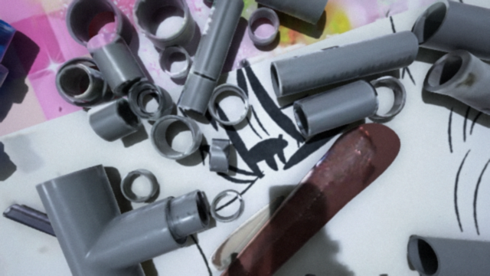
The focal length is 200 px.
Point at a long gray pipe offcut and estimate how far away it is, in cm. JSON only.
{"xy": [220, 11], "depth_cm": 12.7}
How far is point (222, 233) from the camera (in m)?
0.155
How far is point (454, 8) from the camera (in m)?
0.122
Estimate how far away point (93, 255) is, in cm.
12.0
